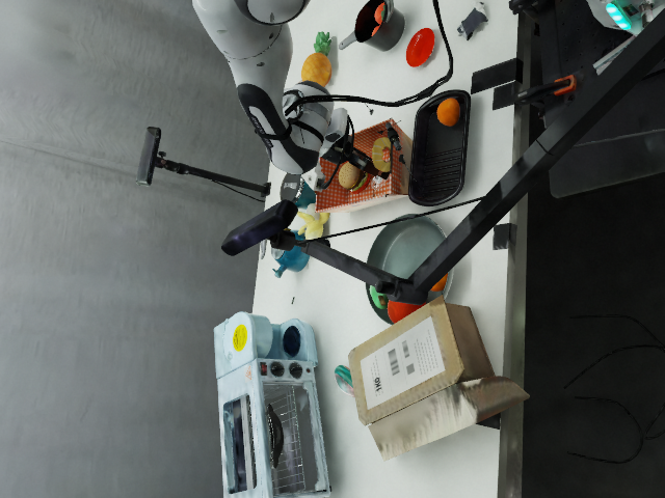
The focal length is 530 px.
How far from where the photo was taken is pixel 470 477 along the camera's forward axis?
0.978 meters

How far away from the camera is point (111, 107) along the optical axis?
1940 millimetres

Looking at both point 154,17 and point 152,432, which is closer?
point 152,432

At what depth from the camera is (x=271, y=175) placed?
1737mm

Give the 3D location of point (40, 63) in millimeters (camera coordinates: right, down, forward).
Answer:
(-995, -631, 1806)

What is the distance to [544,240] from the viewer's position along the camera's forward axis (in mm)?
1778

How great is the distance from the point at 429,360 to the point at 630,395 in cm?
88.7

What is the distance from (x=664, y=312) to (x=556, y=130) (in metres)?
1.191

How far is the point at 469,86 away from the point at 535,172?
64.5cm

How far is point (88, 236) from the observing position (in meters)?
1.823

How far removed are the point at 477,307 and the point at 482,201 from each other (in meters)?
0.469

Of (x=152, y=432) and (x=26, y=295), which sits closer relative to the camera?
(x=26, y=295)

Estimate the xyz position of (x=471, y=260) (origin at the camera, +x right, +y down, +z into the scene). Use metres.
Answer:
(0.277, 0.024, 1.060)

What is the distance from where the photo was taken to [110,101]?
6.369ft

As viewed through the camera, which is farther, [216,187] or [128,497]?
[216,187]

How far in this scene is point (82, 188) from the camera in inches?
72.19

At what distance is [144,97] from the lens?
6.654 feet
